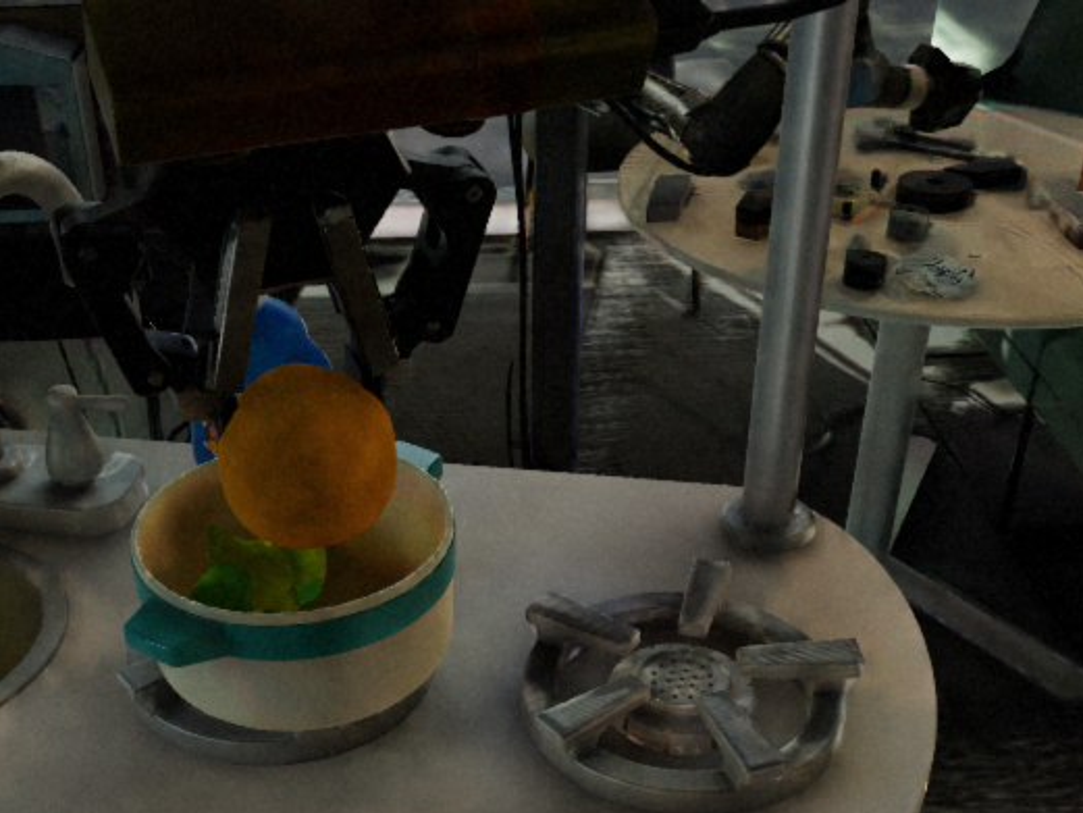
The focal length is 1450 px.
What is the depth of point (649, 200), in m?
2.212
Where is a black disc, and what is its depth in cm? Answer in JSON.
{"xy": [942, 196], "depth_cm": 220.6}
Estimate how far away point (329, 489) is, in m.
0.474
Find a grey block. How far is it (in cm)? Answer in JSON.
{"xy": [1079, 217], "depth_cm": 211.8}
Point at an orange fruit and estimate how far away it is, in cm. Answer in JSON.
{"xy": [306, 495], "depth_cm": 47.4}
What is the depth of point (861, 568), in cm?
67.1
